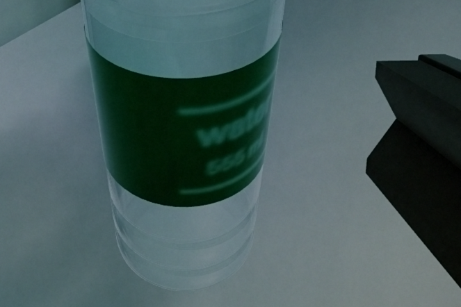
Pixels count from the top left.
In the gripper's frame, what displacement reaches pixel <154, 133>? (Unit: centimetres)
0.5 centimetres left; 2.3 centimetres down; 5.0 centimetres forward
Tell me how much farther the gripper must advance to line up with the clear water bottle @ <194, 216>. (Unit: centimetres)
6.6 centimetres
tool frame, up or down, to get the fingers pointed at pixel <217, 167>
down
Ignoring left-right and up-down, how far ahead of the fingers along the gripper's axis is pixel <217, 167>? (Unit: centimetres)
5.8 centimetres
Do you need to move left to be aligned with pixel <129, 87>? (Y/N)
Y
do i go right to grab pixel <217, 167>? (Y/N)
Y
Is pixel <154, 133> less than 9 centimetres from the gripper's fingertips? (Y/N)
Y
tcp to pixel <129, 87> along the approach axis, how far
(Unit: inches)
1.8 inches
